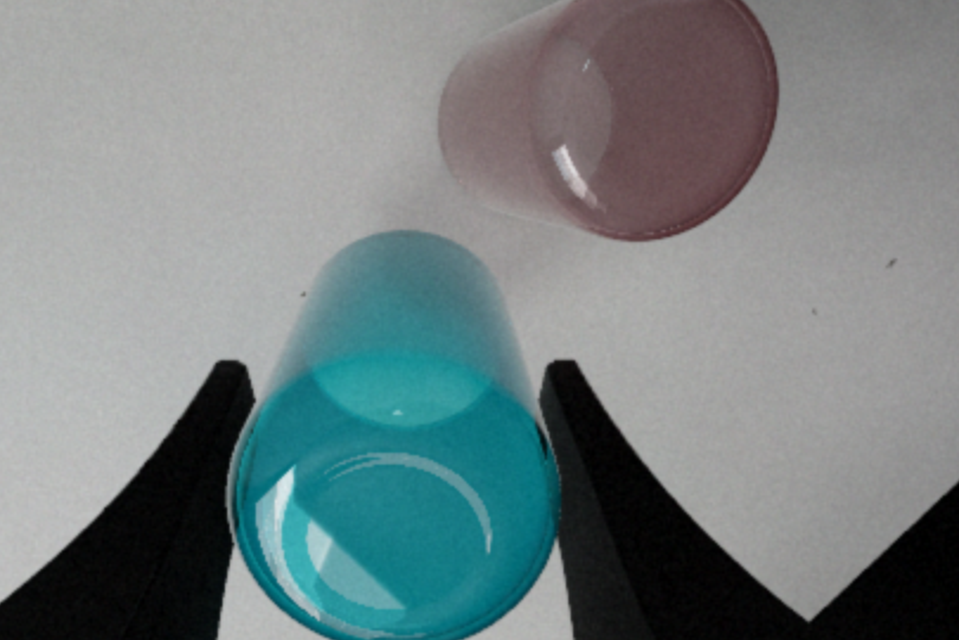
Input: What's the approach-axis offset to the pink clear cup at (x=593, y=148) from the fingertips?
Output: 0.035 m
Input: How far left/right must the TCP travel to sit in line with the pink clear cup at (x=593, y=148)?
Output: Right: 0.044 m
